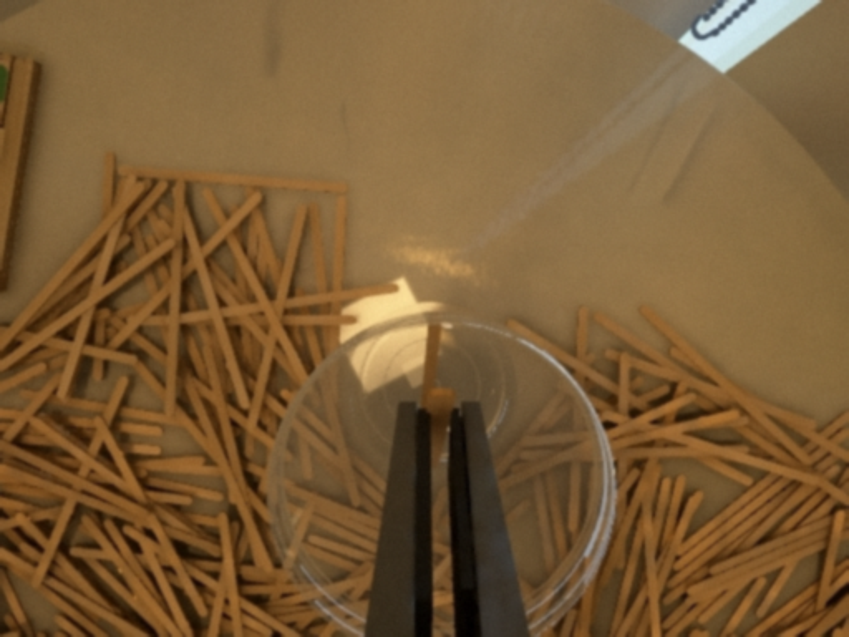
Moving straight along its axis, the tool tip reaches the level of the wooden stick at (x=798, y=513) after 9.1 centimetres.
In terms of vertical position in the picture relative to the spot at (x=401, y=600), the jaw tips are further up.
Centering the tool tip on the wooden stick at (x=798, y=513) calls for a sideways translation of 22.9 centimetres to the right.
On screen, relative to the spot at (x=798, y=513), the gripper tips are higher.
